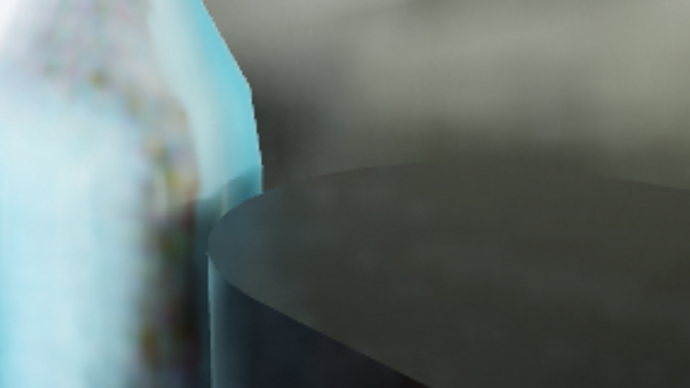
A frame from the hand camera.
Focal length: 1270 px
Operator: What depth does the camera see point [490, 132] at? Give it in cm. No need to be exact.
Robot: 10 cm
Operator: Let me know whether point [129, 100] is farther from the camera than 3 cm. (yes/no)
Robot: yes
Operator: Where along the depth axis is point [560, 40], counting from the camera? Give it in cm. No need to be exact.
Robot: 10 cm
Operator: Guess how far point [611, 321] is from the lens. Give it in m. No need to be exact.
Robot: 0.05 m
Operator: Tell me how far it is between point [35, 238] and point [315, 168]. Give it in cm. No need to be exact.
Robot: 4 cm
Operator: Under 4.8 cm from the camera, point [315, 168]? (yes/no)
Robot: no
